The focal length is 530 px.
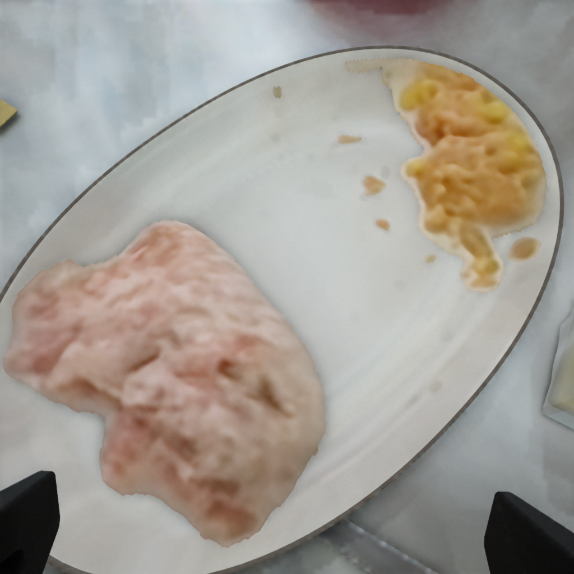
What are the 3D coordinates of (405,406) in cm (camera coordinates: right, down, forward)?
(5.4, 5.4, 24.1)

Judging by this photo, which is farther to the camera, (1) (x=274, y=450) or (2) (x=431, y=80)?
(2) (x=431, y=80)

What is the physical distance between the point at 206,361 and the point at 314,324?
0.195 feet

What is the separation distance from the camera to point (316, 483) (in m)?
0.224

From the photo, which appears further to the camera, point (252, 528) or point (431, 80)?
point (431, 80)

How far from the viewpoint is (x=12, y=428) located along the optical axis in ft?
0.719

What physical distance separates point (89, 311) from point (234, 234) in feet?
0.270

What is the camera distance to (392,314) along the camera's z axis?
266mm

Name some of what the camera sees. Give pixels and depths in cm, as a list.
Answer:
- pink meat filling (204, 354): 23.0 cm
- white oval plate (357, 245): 27.8 cm
- orange corn filling (459, 202): 28.2 cm

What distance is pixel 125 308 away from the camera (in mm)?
235

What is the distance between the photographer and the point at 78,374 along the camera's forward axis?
22.8cm

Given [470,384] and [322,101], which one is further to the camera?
[322,101]

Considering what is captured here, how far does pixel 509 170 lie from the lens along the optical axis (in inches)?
11.14

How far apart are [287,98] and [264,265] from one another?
0.316 ft

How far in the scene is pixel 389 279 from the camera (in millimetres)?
273

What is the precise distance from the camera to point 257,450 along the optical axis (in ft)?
0.722

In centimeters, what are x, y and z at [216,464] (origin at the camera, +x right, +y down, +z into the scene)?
(-2.9, 7.2, 21.6)

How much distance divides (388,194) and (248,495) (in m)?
0.171
